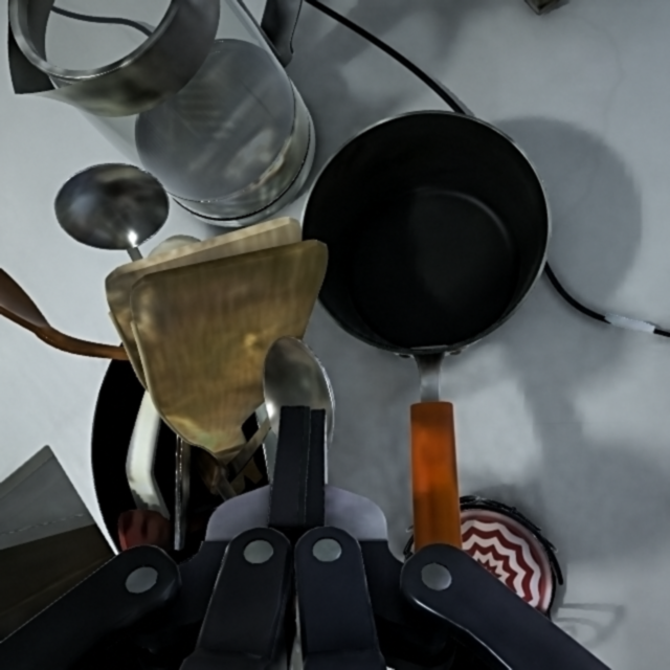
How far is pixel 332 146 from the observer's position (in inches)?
22.77

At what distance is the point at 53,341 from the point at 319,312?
230 millimetres

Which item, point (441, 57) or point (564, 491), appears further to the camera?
point (441, 57)

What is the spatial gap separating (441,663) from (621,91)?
53.8 cm

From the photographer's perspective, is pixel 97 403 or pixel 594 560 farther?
pixel 594 560

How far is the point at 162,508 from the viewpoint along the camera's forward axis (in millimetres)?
429

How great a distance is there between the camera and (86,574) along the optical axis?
1.404m

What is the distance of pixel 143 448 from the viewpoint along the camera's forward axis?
1.371 ft

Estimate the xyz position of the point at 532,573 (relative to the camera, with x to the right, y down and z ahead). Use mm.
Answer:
(148, 179, 474)

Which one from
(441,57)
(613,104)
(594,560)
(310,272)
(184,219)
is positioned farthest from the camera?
(184,219)

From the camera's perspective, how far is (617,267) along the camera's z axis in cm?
50.8

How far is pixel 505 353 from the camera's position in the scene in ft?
1.702

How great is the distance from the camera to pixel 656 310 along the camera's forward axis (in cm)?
49.7

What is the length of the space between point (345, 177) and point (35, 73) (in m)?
0.220

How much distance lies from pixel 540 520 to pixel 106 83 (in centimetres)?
43.5

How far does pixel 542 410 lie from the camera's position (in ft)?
1.661

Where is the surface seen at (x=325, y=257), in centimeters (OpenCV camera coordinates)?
(-0.5, -3.7, 29.6)

